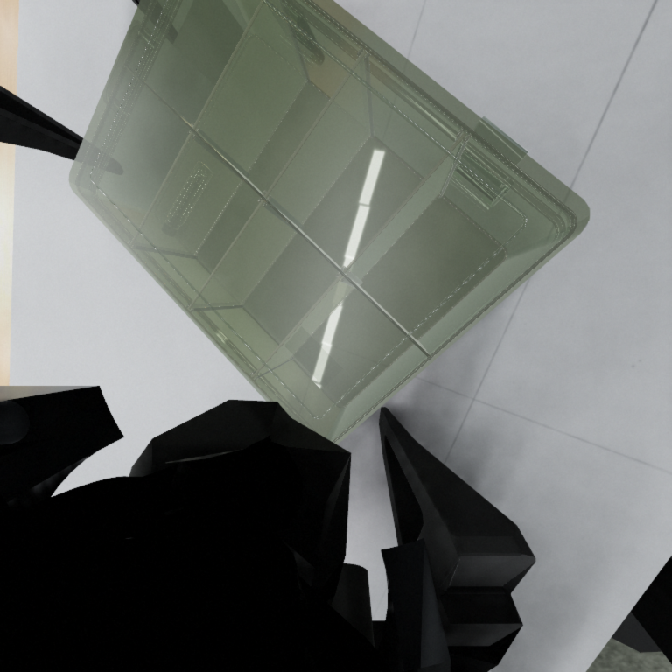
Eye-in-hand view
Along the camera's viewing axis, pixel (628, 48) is 9 cm out.
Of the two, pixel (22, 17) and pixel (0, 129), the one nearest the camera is pixel (0, 129).
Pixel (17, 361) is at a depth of 22 cm.
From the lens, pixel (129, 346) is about 18 cm away.
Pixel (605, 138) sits 10 cm from the camera.
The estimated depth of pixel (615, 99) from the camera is 10 cm.
